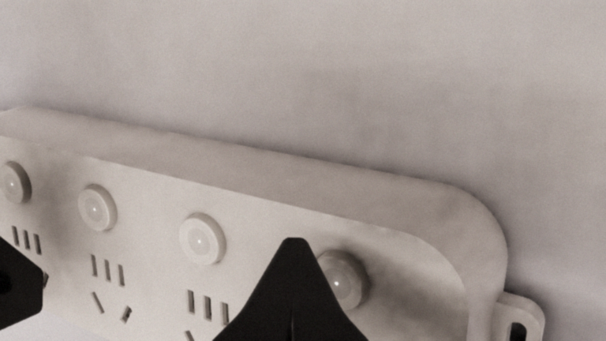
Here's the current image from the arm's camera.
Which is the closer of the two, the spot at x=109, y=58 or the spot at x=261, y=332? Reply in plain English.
When the spot at x=109, y=58 and the spot at x=261, y=332 are compared by distance to the camera, the closer is the spot at x=261, y=332.

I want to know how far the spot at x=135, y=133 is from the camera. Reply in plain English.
In camera coordinates, the spot at x=135, y=133 has a depth of 18.7 cm.

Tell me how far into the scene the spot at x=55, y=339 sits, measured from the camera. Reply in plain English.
From the lens, the spot at x=55, y=339 is about 26.8 cm away.

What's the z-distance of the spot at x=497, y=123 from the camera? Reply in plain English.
The camera's distance to the spot at x=497, y=123 comes out to 13.3 cm.

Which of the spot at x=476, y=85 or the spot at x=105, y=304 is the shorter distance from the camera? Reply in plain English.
Looking at the spot at x=476, y=85 and the spot at x=105, y=304, what sits nearer the lens is the spot at x=476, y=85.

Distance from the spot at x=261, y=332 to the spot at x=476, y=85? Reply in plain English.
The actual distance between the spot at x=476, y=85 and the spot at x=261, y=332 is close to 8.6 cm.

